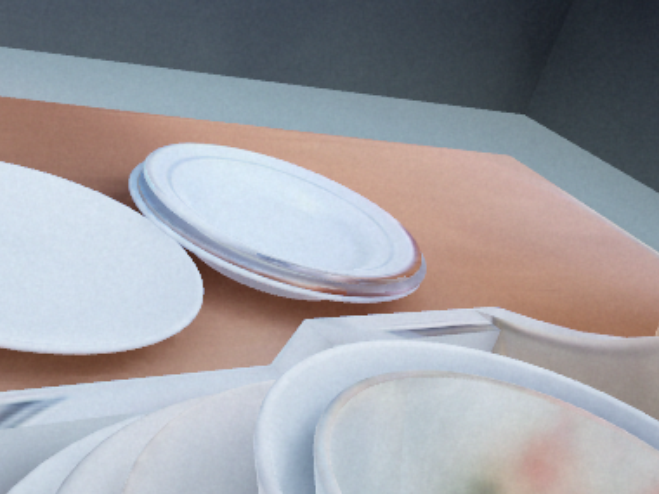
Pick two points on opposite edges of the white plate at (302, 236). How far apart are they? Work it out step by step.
Real span ≈ 14.3 cm
Edges: (144, 163), (419, 266)
Span in pixels = √((419 - 144)² + (266 - 163)²) = 294 px
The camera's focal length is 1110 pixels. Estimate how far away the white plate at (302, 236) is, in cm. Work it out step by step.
Distance from the camera = focal length · real span / span in pixels = 1110 · 14.3 / 294 = 54.0 cm
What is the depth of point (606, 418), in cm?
30.7
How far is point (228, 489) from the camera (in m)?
0.279
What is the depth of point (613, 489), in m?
0.294
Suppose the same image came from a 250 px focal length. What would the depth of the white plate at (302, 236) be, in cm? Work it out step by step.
Distance from the camera = focal length · real span / span in pixels = 250 · 14.3 / 294 = 12.2 cm
